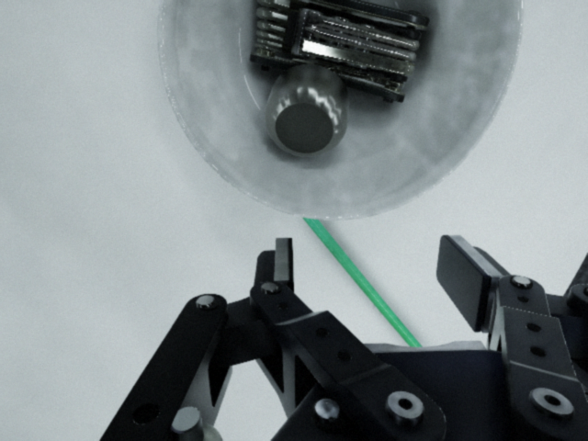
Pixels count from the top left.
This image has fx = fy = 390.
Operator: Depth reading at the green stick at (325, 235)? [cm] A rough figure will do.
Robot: It's roughly 27 cm from the lens.
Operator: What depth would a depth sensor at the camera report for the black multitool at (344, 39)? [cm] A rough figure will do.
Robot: Its depth is about 19 cm.
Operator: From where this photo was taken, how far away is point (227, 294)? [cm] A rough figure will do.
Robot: 30 cm, roughly.
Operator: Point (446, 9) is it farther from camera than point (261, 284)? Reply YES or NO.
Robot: YES
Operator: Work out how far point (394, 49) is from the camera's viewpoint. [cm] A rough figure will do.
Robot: I'd estimate 20 cm.
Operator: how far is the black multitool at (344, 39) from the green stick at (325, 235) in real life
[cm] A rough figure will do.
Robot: approx 13 cm
